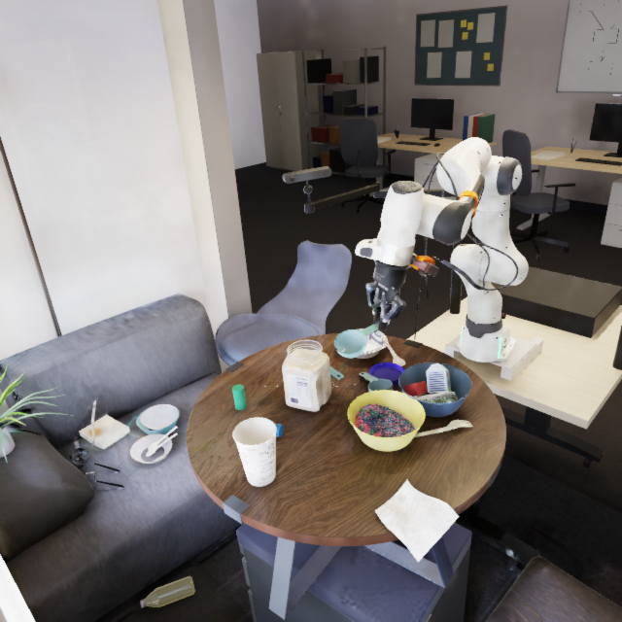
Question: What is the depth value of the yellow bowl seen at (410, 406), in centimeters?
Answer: Maybe 125 cm.

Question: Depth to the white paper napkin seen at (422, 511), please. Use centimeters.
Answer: Roughly 102 cm.

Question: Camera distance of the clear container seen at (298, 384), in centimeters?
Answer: The depth is 130 cm.

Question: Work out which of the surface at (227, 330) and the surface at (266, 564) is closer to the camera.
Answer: The surface at (266, 564) is nearer the lens.

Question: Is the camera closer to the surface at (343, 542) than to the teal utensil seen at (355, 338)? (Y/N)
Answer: Y

